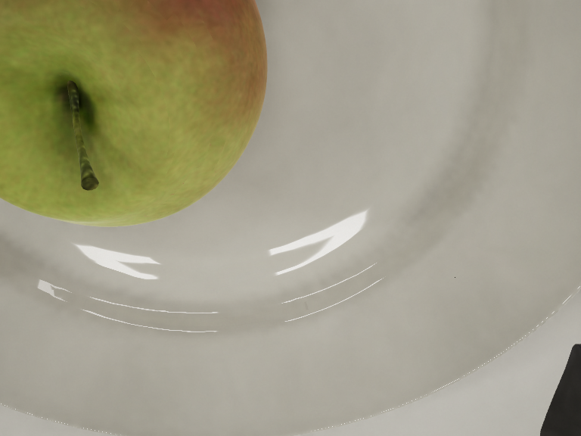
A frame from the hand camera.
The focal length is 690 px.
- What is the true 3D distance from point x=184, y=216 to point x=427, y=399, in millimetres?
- Looks like 129 millimetres.
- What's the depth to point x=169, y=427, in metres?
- That's 0.236 metres.
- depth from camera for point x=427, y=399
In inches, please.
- Approximately 10.7 inches.
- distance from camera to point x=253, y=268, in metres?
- It's roughly 0.221 metres from the lens.
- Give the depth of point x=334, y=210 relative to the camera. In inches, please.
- Point x=334, y=210 sits about 8.2 inches away.
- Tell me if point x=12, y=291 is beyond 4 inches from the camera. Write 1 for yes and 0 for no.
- 1
